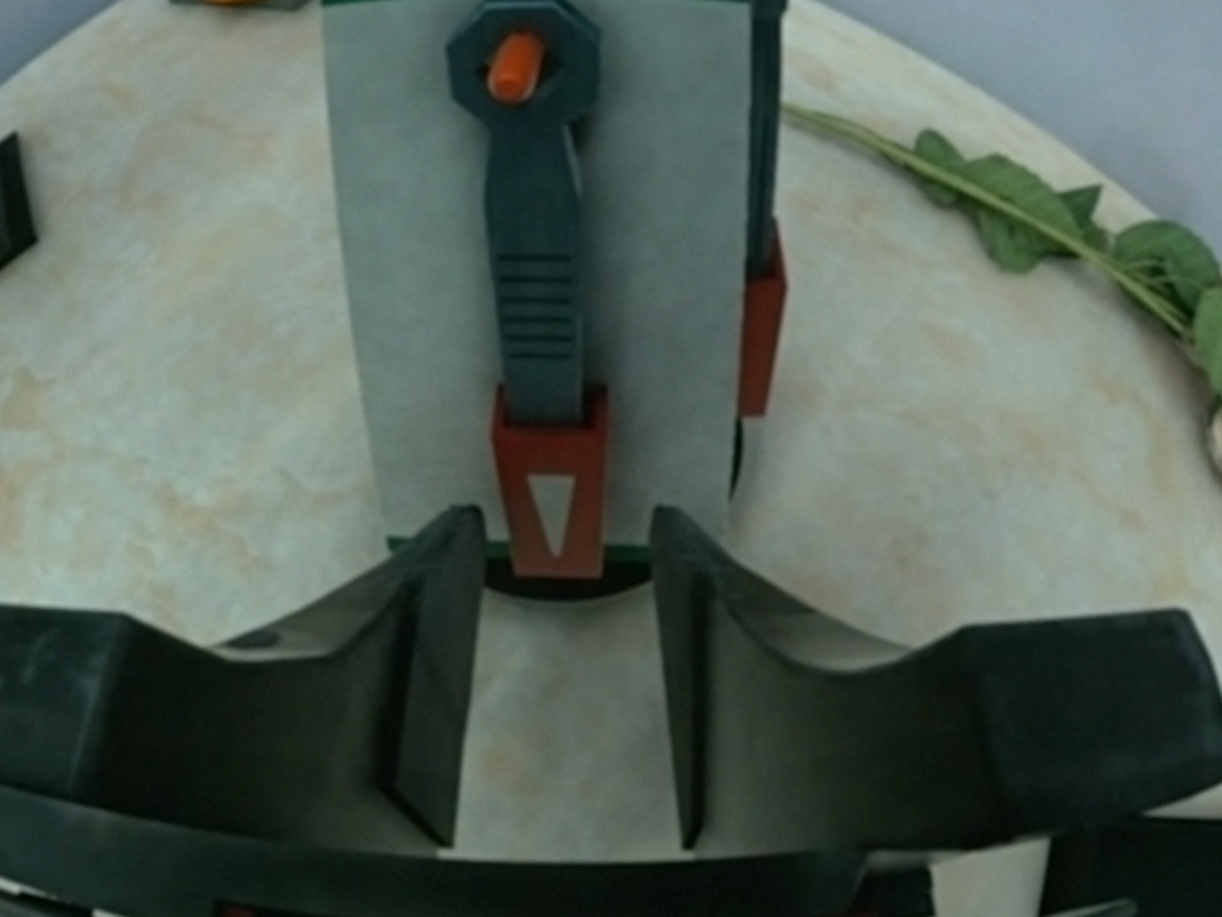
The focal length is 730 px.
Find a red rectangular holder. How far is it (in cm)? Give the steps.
Location: (545, 483)
Opposite edges: (497, 478), (606, 481)
Span in the image = √((606 - 497)² + (481 - 478)²) = 109 px
True span ≈ 2.1 cm
Depth = focal length · true span / span in the image = 730 · 2.1 / 109 = 14.1 cm
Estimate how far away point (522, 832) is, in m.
0.19
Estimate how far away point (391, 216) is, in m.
0.10
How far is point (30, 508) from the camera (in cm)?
22.1
